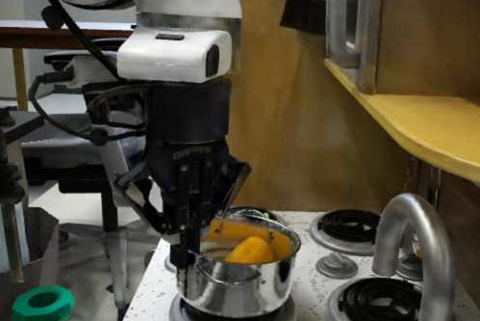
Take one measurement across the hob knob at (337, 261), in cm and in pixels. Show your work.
Physical size ≈ 3.5 cm
Endpoints: (324, 261), (352, 261)
Size in the image = 352 − 324 = 28 px
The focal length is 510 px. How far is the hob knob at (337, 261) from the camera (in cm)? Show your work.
Depth = focal length × physical size ÷ size in the image = 510 × 3.5 ÷ 28 = 63.8 cm
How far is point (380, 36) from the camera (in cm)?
43.7
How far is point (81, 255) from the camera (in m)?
1.610
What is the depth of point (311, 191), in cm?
80.5
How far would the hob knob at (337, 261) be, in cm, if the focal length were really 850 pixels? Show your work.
Depth = focal length × physical size ÷ size in the image = 850 × 3.5 ÷ 28 = 106.2 cm
